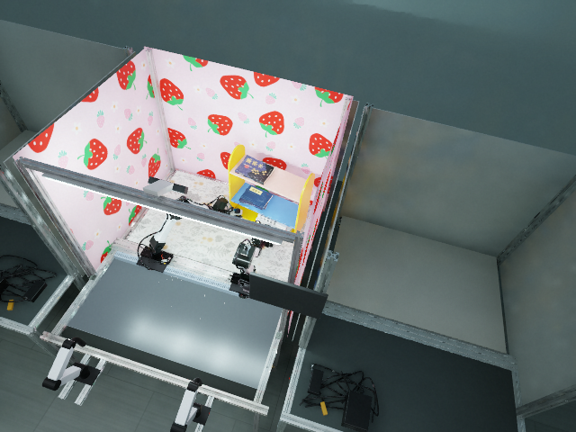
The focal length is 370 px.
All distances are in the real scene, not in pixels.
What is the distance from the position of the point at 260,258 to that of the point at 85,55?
1.695m

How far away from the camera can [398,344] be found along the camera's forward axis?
83.63 inches

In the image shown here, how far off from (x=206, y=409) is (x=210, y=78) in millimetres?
1828

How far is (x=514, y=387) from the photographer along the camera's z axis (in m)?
2.026

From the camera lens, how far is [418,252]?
2.550 metres

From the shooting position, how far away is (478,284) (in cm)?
242.6

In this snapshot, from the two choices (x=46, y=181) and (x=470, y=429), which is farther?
(x=470, y=429)

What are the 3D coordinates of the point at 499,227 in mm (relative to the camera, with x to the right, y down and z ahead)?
(1393, 74, 2428)

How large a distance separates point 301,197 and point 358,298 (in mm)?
725

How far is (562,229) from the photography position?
2039 mm

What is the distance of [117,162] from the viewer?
2.193 meters

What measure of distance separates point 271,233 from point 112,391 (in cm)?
196.4

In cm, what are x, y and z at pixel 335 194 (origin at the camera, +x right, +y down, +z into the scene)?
(49.8, -22.3, 387.9)

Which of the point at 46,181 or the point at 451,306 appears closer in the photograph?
the point at 46,181

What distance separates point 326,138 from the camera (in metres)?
2.288

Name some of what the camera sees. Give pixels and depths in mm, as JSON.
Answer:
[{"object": "dark purple book", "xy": [253, 171], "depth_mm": 2298}, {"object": "blue book", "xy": [262, 201], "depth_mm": 2495}]

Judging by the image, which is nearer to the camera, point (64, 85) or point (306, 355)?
point (306, 355)

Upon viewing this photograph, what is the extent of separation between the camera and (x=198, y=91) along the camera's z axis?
230.6 cm
